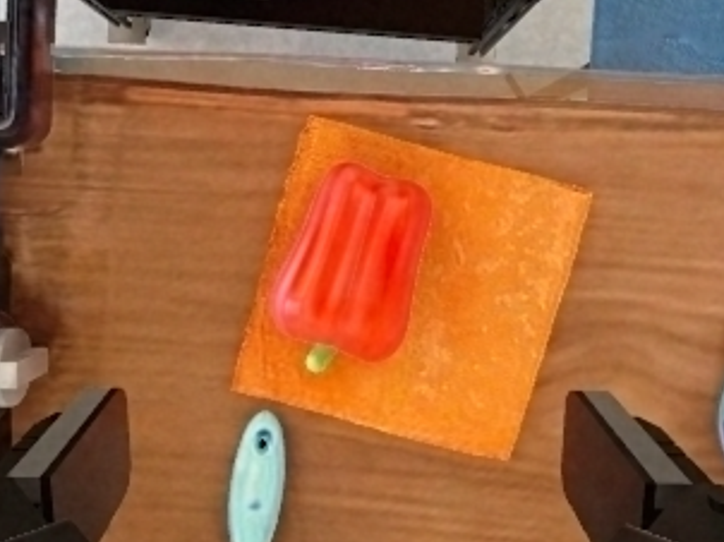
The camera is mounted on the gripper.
[request] What's the lateral misalignment of the stove knob relative to the jaws (inches)? A rough figure will do. Write numbers in words.
[reply] Left: five inches
[request] Tell me the along-axis distance from the gripper's tips to the stove knob. Answer in inches. A rough figure will do. Write numbers in words.
[reply] Four inches
[request] What distance along the pointing axis separates the jaws from the red bell pepper (inches)? A rough figure will do. Write numbers in words.
[reply] Three inches
